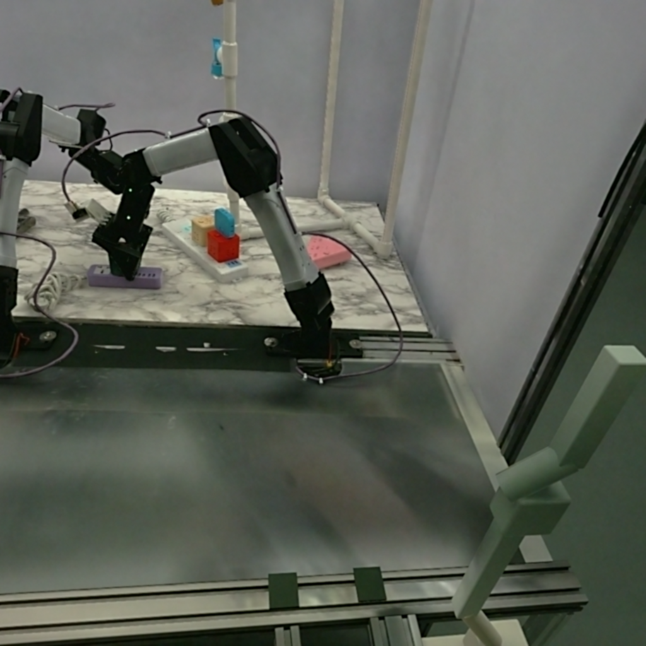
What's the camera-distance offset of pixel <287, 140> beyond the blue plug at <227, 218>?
0.41m
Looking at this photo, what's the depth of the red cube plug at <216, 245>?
1.23m
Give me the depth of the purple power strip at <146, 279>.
1.17m
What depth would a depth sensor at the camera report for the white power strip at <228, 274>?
1.23m
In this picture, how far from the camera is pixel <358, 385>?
1.00m
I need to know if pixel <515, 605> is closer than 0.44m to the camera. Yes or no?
no
